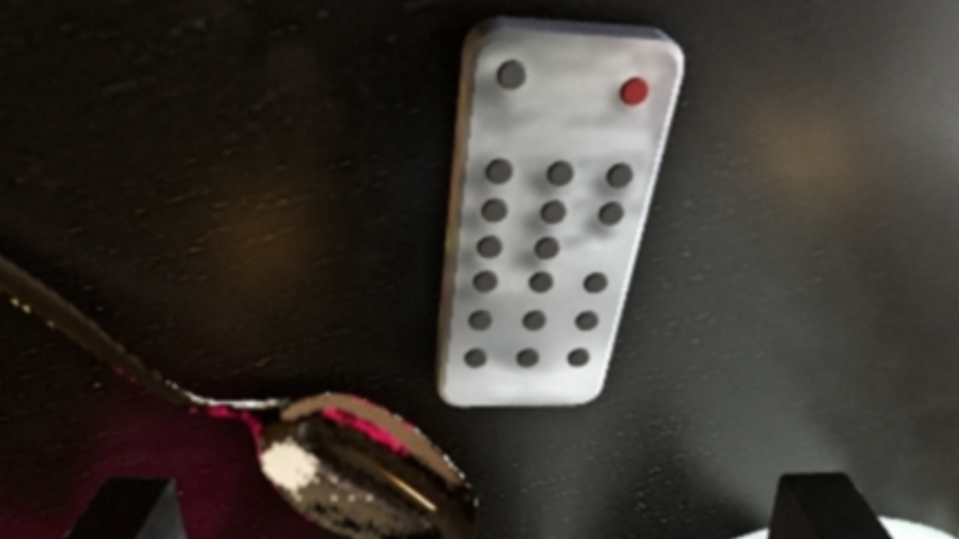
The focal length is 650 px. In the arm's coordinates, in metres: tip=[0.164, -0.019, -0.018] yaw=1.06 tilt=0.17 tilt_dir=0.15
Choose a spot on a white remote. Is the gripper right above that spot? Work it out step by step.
White remote: at (584, 85)
Going straight down, the gripper lands at: (444, 191)
Offset right in the picture: about 0.028 m
Offset up in the picture: about 0.028 m
Picture right, in the arm's axes = (cos(yaw), sin(yaw)) = (cos(1.06), sin(1.06)) = (0.489, 0.872)
Picture up, in the arm's axes = (-sin(yaw), cos(yaw)) = (-0.872, 0.489)
Move = offset right * picture right + offset up * picture up = 0.028 * (0.489, 0.872) + 0.028 * (-0.872, 0.489) = (-0.011, 0.038) m
Target = tip + move = (0.164, -0.019) + (-0.011, 0.038) = (0.153, 0.019) m
Distance to move = sqrt((-0.011)^2 + 0.038^2) = 0.040 m
Lined up (within 0.02 m)? 0.040 >= 0.02, so no
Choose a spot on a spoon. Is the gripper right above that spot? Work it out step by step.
Spoon: at (327, 462)
Going straight down, the gripper lands at: (444, 191)
Offset right in the picture: about -0.035 m
Offset up in the picture: about -0.083 m
Picture right, in the arm's axes = (cos(yaw), sin(yaw)) = (cos(1.06), sin(1.06)) = (0.489, 0.872)
Picture up, in the arm's axes = (-sin(yaw), cos(yaw)) = (-0.872, 0.489)
Move = offset right * picture right + offset up * picture up = -0.035 * (0.489, 0.872) + (-0.083) * (-0.872, 0.489) = (0.055, -0.071) m
Target = tip + move = (0.164, -0.019) + (0.055, -0.071) = (0.219, -0.090) m
Distance to move = sqrt(0.055^2 + (-0.071)^2) = 0.090 m
Lined up (within 0.02 m)? 0.090 >= 0.02, so no
